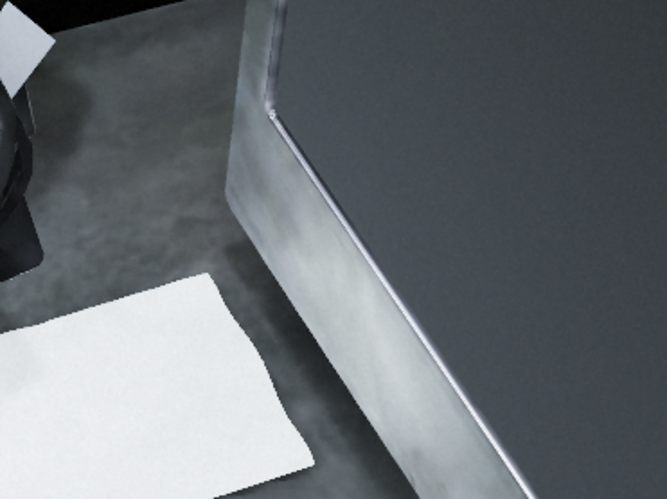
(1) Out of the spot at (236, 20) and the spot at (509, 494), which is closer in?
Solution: The spot at (509, 494).
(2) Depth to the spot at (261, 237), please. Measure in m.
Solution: 0.877 meters.
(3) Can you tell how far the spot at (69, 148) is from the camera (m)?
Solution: 0.932 meters.
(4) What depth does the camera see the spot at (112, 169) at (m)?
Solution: 0.928 meters.
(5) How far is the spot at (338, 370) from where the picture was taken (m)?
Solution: 0.856 meters.
